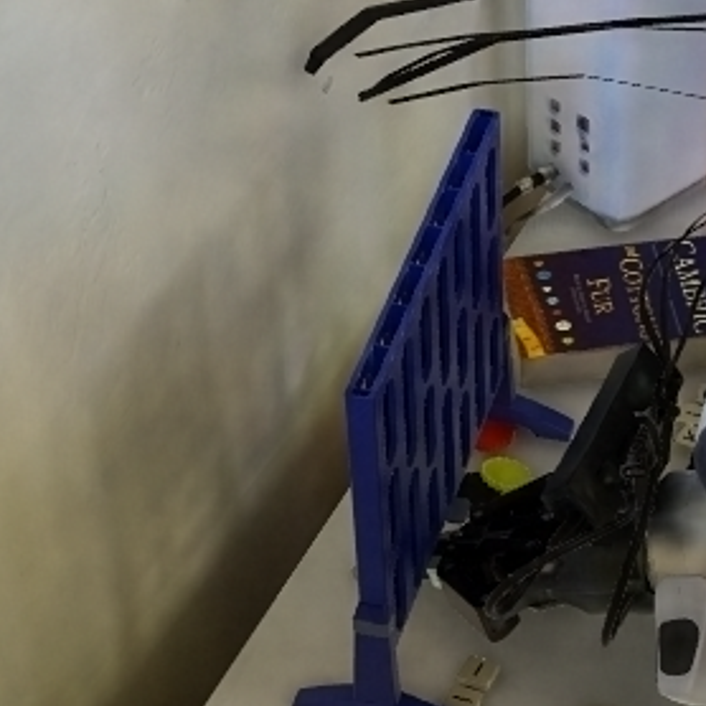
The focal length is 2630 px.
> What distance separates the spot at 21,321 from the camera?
1.35 m
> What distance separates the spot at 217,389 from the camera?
1.58 m
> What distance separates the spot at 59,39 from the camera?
1.31 m
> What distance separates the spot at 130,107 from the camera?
1.39 m
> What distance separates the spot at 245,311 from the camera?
1.58 m
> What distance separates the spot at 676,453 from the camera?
1.66 m
